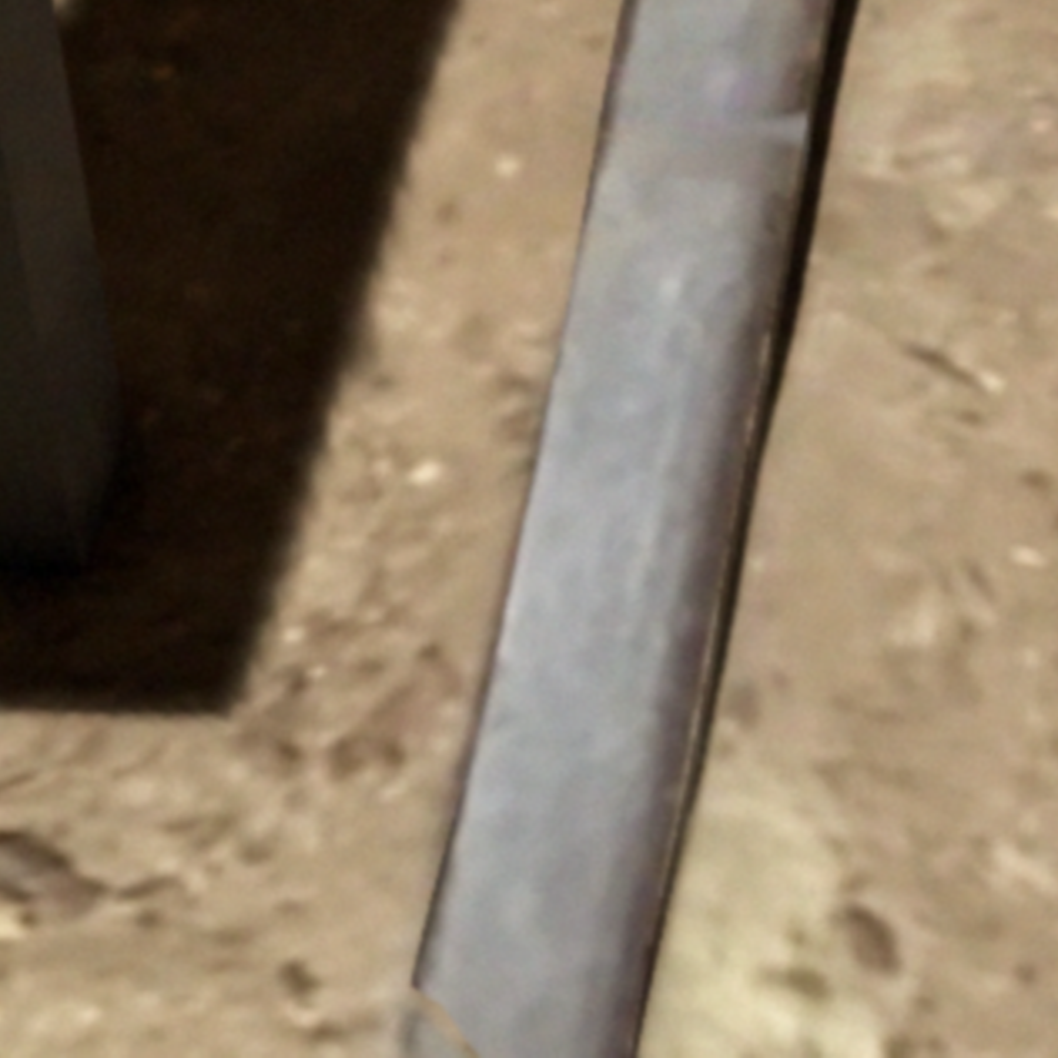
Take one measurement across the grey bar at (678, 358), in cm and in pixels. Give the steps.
Physical size ~ 4.5 cm
Opposite edges: (563, 333), (769, 378)
Apparent size = sqrt((769 - 563)**2 + (378 - 333)**2) = 211 px
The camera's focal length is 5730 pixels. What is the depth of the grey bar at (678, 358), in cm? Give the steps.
Distance from the camera = focal length * physical size / apparent size = 5730 * 4.5 / 211 = 122.2 cm
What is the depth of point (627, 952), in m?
1.068
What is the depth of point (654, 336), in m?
1.195
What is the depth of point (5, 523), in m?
1.186
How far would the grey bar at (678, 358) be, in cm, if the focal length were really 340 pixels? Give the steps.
Distance from the camera = focal length * physical size / apparent size = 340 * 4.5 / 211 = 7.3 cm
